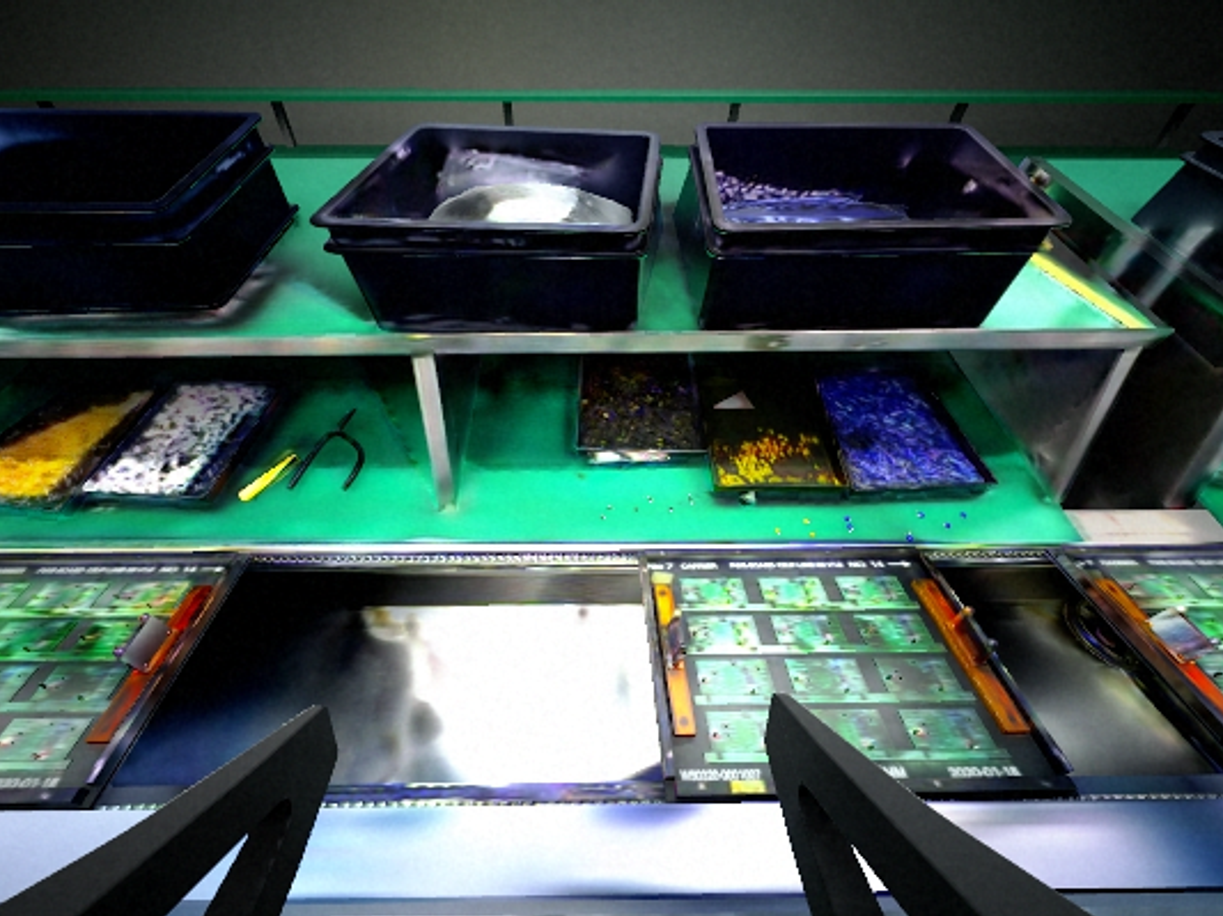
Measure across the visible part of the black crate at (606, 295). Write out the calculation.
Actual size: about 31.6 cm
Edges: (312, 226), (662, 226)
Size in the image = 662 - 312 = 350 px
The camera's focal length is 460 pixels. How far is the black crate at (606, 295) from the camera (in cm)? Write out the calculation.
Distance from the camera = focal length * actual size / size in the image = 460 * 31.6 / 350 = 41.5 cm
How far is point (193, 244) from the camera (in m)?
0.44
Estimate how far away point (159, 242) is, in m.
0.42
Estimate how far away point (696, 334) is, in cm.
46.7
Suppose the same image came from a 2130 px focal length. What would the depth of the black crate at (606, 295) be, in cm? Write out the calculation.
Distance from the camera = focal length * actual size / size in the image = 2130 * 31.6 / 350 = 192.3 cm
